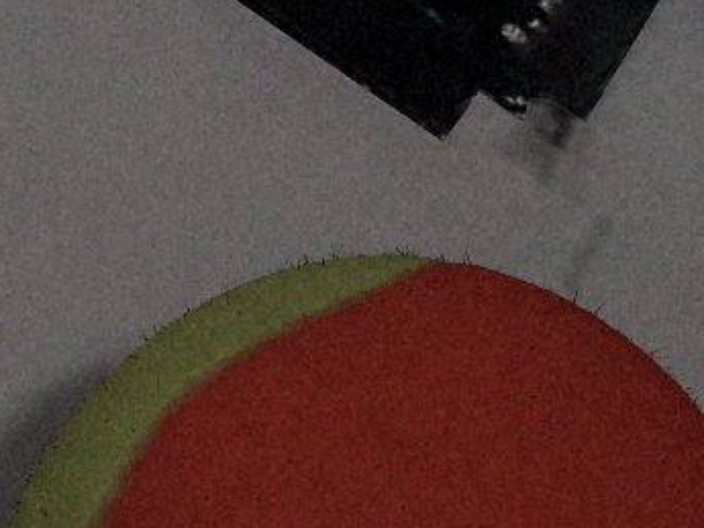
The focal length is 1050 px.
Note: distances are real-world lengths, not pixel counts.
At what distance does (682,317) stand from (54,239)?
11.8 cm

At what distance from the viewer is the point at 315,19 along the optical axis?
213 mm

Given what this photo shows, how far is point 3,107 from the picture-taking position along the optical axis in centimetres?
18.0

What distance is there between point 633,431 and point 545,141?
15.0cm

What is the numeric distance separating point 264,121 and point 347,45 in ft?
0.094

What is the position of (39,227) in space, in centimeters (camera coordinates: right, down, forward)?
(-5.1, -0.6, 17.1)

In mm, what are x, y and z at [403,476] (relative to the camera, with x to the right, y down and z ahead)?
(3, 13, 66)

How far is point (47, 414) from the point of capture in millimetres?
157

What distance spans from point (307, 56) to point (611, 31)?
0.078 meters

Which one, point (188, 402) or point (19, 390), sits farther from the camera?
point (19, 390)

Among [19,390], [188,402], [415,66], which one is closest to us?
[188,402]

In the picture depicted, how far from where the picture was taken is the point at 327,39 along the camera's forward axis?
0.211m

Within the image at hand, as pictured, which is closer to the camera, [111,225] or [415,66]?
[111,225]

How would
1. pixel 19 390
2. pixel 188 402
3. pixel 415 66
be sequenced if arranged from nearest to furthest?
pixel 188 402, pixel 19 390, pixel 415 66

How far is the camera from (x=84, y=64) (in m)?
0.190

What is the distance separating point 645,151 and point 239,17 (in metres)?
0.091

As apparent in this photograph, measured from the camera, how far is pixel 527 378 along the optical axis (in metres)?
0.072

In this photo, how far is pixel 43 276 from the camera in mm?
167

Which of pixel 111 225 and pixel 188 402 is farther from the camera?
pixel 111 225

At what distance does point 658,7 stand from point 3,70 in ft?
0.508

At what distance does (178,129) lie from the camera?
18.9 centimetres

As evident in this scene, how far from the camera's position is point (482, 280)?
0.084 metres

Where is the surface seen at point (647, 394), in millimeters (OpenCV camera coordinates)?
(22, 10, 78)
